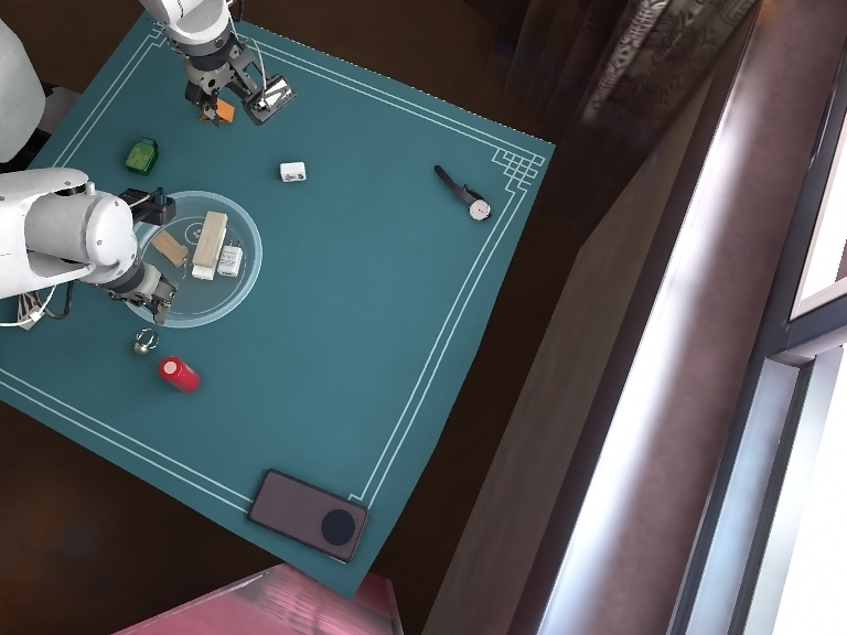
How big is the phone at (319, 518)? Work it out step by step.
Actual size ≈ 15.7 cm
Edges: (257, 493), (360, 536)
Apparent size = √((360 - 257)² + (536 - 493)²) = 112 px
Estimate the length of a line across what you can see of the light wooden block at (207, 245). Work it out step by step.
Actual size ≈ 9.2 cm
Edges: (201, 266), (218, 212)
Apparent size = √((218 - 201)² + (266 - 212)²) = 57 px
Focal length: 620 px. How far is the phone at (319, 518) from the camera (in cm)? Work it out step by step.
Depth = focal length · actual size / apparent size = 620 · 15.7 / 112 = 86.9 cm
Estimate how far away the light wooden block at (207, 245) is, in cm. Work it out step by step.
Depth = focal length · actual size / apparent size = 620 · 9.2 / 57 = 100.1 cm
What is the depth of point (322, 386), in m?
0.933
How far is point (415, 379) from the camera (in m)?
0.936
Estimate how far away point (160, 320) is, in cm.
83.0
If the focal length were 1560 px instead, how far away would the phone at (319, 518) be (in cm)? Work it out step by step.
Depth = focal length · actual size / apparent size = 1560 · 15.7 / 112 = 218.7 cm
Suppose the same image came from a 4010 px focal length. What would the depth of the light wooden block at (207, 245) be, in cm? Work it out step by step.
Depth = focal length · actual size / apparent size = 4010 · 9.2 / 57 = 647.2 cm
